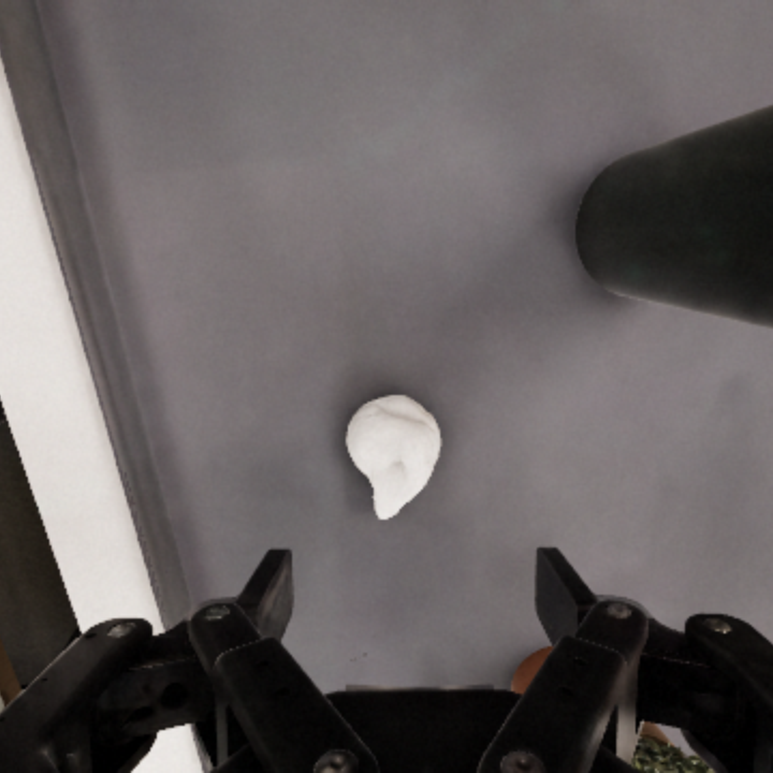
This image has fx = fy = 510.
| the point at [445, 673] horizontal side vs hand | right |
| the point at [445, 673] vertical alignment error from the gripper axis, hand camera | down: 14.7 cm |
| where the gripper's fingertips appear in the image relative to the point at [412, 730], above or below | above |
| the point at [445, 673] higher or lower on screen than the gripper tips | lower |
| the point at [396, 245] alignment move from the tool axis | left: 0.7 cm, up: 12.2 cm |
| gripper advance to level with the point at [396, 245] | 10.2 cm |
